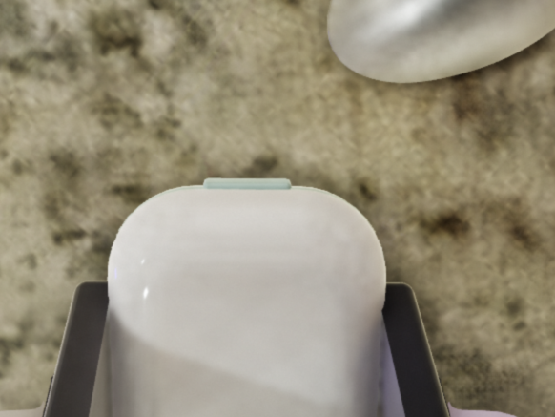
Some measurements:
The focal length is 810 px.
[request] How far is the point at 180,15 from where the picture was taken? (in centimetres) Return JSON.
[reply] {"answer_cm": 14.7}
[request] Which one is more in the foreground, the point at 365,390 or the point at 540,66? Return JSON.
[reply] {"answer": "point at 365,390"}
[request] camera to the point at 336,375 distance pls
(in centimetres) Return JSON.
[reply] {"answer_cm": 12.7}
[request] Check whether the distance from the camera to the point at 40,153 is below 7cm. Return JSON.
[reply] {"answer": false}
[request] How far are the point at 540,66 and the point at 61,323 from each other? (in centimetres) Return JSON.
[reply] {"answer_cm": 10.6}
